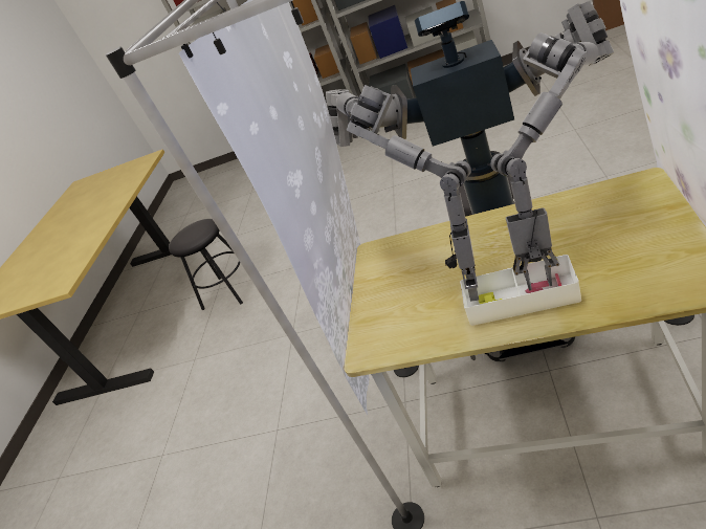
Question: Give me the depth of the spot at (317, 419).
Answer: 246 cm.

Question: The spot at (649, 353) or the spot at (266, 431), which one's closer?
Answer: The spot at (649, 353).

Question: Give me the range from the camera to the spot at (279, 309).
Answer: 135 cm.

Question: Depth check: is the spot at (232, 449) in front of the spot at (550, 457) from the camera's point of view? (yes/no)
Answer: No.

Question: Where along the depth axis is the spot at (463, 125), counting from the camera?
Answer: 178 cm.

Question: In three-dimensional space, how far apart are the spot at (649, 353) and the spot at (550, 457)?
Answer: 57 cm.

